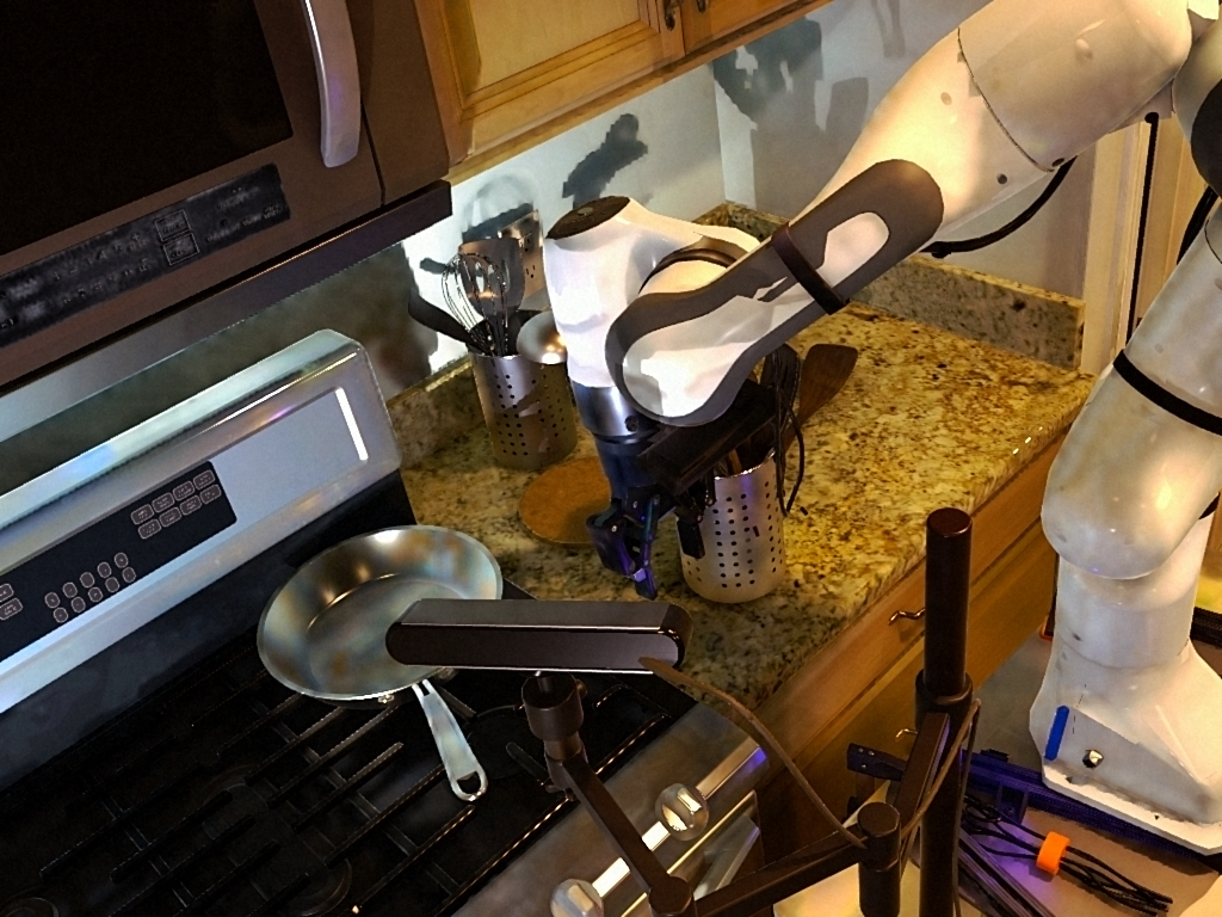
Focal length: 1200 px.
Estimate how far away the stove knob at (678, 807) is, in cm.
109.1
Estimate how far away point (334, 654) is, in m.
1.320
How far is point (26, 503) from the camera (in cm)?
117.5
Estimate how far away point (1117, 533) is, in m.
0.860
